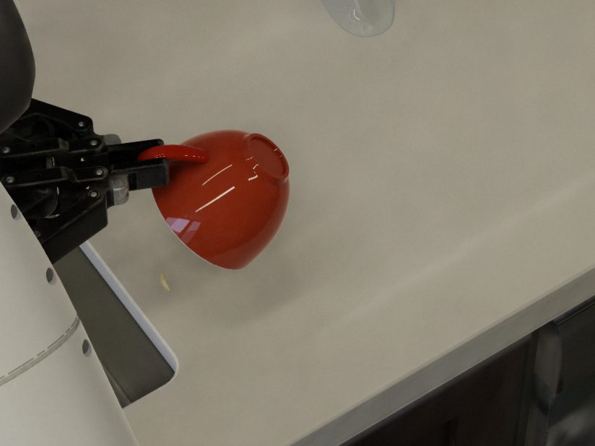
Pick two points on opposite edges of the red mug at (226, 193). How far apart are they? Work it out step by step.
Actual span ~ 9.1 cm
Edges: (200, 133), (255, 259)
Apparent span = sqrt((255 - 200)**2 + (259 - 133)**2) = 137 px
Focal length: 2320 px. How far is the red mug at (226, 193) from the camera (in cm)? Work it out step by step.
Depth = focal length * actual span / apparent span = 2320 * 9.1 / 137 = 154.1 cm
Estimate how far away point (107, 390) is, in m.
0.959
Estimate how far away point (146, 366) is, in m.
1.642
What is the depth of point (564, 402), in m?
1.709
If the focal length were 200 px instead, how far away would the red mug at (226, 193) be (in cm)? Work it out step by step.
Depth = focal length * actual span / apparent span = 200 * 9.1 / 137 = 13.3 cm
